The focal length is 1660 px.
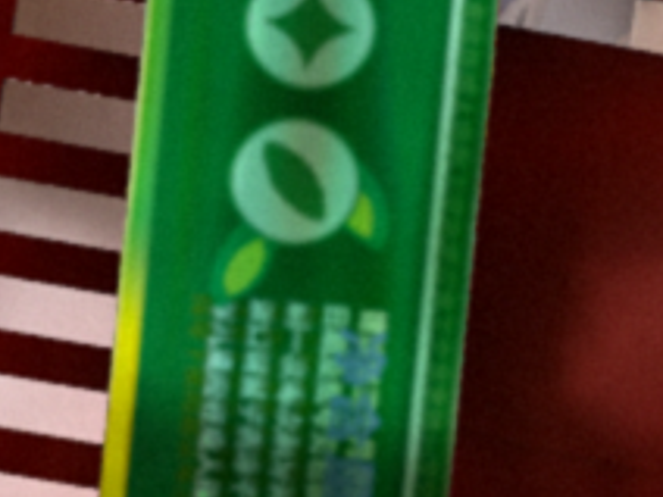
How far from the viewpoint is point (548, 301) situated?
0.839 ft

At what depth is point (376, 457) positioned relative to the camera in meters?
0.201

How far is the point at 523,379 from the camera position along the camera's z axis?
0.839 feet

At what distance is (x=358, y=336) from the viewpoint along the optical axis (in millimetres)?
201

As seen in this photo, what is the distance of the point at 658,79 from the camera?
25.5 centimetres

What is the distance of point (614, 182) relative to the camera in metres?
0.256

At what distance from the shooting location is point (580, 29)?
877mm

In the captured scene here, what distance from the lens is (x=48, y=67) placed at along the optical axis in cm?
25.7

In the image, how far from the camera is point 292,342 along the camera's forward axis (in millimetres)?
201
